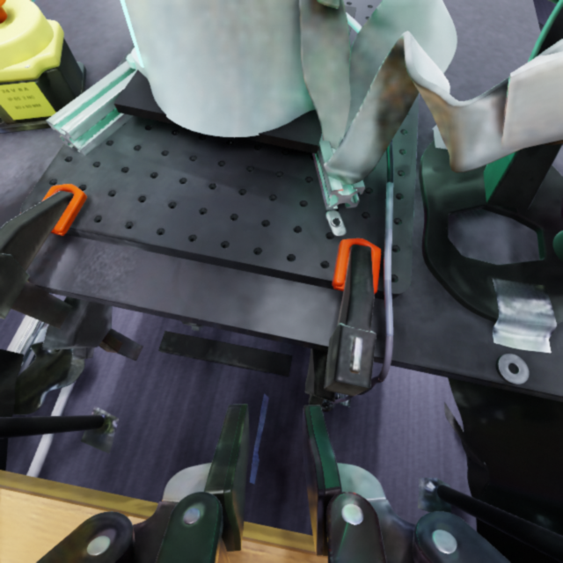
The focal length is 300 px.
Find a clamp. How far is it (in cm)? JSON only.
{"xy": [355, 259], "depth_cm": 20.4}
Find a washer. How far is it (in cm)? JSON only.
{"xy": [520, 376], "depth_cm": 20.2}
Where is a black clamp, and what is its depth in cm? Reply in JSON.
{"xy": [28, 233], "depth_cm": 19.9}
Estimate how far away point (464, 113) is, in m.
0.110
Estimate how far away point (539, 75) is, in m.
0.090
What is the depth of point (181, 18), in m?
0.177
